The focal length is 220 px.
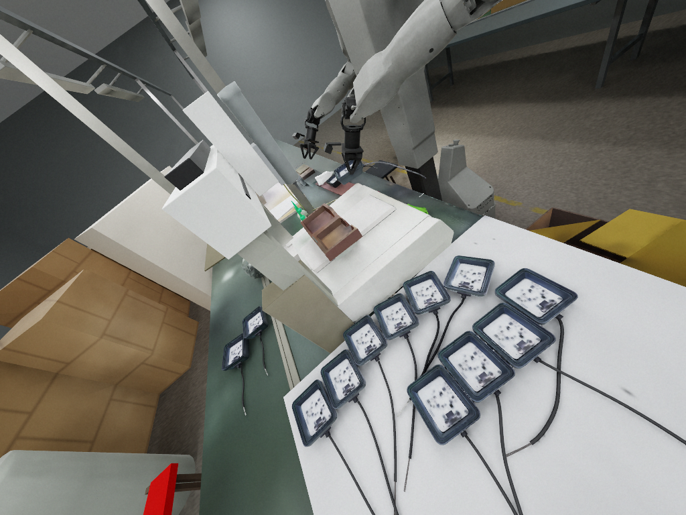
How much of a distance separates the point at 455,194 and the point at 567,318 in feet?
3.539

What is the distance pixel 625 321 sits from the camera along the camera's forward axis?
445mm

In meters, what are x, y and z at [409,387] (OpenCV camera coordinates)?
(0.157, 0.306, 0.516)

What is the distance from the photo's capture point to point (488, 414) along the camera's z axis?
45.5cm

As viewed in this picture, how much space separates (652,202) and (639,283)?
1.391 meters

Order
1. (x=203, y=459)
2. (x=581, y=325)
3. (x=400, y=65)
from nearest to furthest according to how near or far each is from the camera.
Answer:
(x=581, y=325) < (x=400, y=65) < (x=203, y=459)

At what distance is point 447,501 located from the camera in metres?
0.408

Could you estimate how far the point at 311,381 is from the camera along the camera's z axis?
682 mm

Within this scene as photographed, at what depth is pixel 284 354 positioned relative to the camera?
2.619ft

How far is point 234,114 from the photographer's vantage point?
1.739ft

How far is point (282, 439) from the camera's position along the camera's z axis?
627 mm

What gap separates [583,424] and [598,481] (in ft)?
0.247

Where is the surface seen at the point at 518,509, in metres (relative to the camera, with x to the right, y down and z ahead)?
(0.291, 0.416, 0.362)

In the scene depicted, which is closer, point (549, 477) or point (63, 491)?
point (549, 477)

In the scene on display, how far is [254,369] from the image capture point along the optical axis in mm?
833

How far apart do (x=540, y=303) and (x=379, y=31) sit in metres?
1.045

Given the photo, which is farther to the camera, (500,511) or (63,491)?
(63,491)
